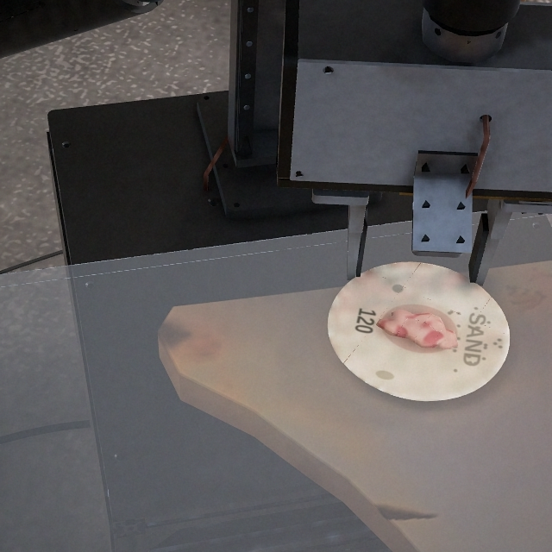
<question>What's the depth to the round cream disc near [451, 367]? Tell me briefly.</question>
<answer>Approximately 67.6 cm.</answer>
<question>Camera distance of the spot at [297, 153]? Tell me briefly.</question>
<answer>Maybe 61.2 cm.</answer>
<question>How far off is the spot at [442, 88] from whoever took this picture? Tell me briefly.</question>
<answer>57.6 cm or so.</answer>
